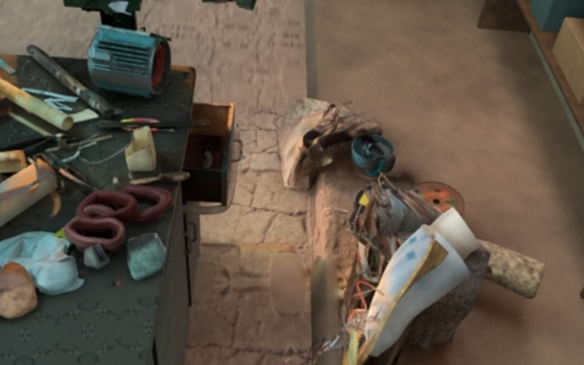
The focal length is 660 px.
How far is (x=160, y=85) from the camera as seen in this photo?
7.366ft

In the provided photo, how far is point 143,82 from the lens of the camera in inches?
83.37

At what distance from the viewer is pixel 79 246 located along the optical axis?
1.73m

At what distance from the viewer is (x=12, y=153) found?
1.91 meters

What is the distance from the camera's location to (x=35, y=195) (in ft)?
5.94

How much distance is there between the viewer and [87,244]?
1688mm

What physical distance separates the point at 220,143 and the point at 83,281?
87.3 centimetres

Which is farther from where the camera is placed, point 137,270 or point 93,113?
point 93,113

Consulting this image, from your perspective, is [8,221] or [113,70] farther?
[113,70]

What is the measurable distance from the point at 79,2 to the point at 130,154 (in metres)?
0.67

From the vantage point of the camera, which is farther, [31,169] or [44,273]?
[31,169]

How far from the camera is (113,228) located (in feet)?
5.75

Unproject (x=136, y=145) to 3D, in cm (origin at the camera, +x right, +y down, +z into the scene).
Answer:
(-45.8, -10.9, 202.4)

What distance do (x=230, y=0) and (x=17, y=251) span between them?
1141 mm

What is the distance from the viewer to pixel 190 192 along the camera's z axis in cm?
218.2

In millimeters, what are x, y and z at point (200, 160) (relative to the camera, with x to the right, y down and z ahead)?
(-315, -78, 2357)

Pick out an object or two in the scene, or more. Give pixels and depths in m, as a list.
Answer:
- pale yellow block (134, 152): 1.898 m
- teal motor housing (138, 57): 2.092 m
- dark red coil (69, 228): 1.702 m

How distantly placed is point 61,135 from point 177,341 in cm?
74.3
